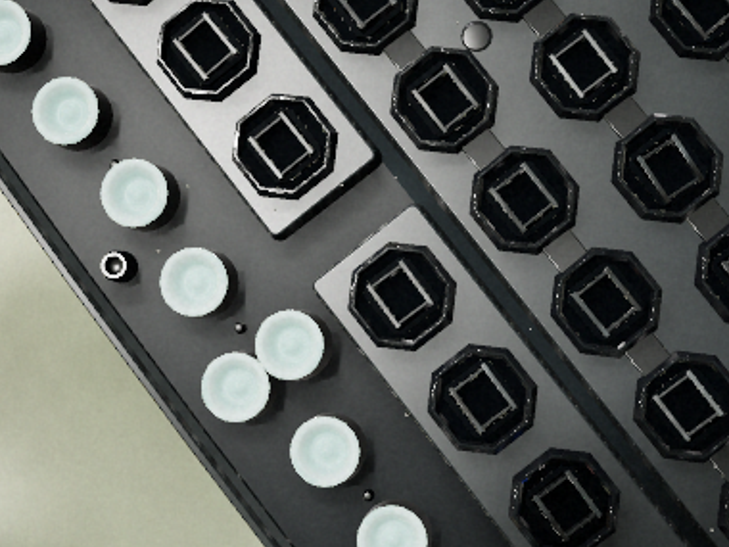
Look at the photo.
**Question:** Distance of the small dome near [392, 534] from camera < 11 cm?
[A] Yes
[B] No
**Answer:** B

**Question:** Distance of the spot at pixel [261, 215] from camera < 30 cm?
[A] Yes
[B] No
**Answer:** A

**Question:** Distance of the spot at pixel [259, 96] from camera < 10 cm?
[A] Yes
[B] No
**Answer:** B

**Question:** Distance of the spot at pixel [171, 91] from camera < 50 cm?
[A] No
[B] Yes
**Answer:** B

